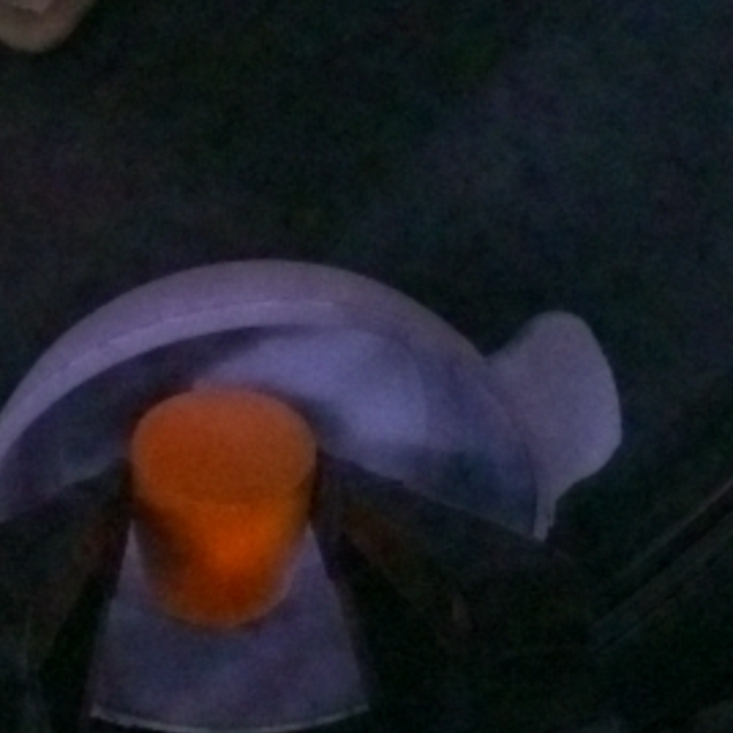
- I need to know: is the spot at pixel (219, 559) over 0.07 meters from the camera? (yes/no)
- yes
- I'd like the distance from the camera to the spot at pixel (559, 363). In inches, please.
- about 4.5 inches
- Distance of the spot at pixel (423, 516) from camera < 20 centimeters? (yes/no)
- yes
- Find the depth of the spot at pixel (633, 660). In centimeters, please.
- about 28.1 centimeters
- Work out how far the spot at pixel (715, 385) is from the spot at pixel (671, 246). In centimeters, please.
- about 5.9 centimeters
